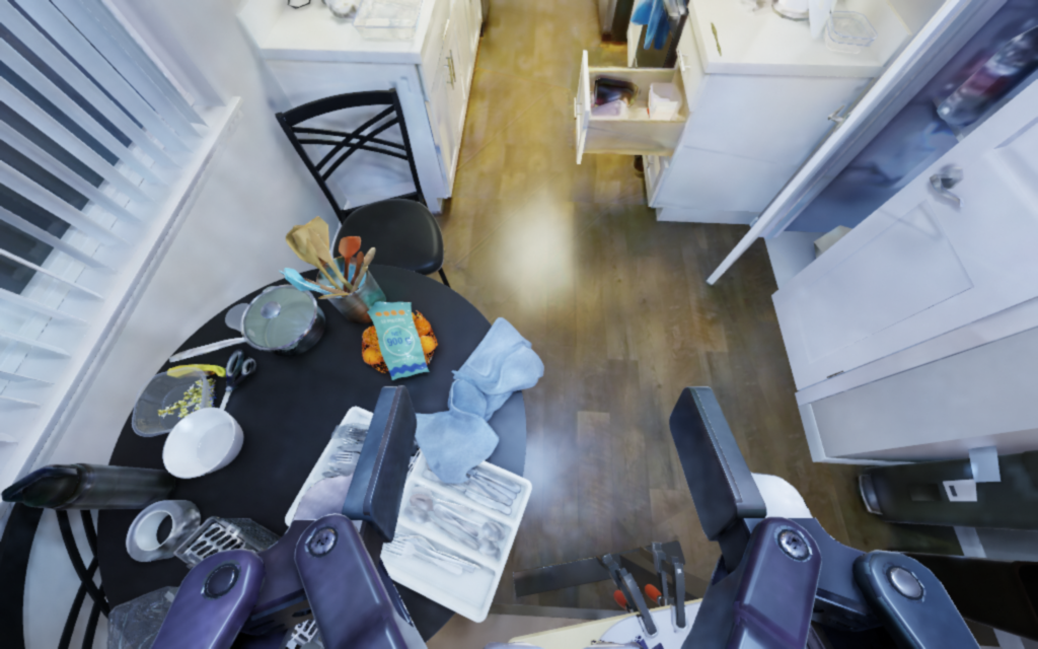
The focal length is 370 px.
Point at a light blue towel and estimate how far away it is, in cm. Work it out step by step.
Pixel: (512, 369)
Edge pixels: (427, 464), (531, 342)
Span in pixels = √((531 - 427)² + (464 - 342)²) = 160 px
Actual span ≈ 41.6 cm
Depth = focal length × actual span / span in pixels = 370 × 41.6 / 160 = 96.2 cm
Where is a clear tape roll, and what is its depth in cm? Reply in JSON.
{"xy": [182, 528], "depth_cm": 83.2}
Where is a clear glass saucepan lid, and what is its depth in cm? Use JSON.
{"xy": [284, 309], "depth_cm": 100.2}
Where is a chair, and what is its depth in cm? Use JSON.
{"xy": [395, 240], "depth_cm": 156.3}
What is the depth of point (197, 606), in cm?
7.0
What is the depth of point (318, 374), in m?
1.035
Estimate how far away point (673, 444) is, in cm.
164.9
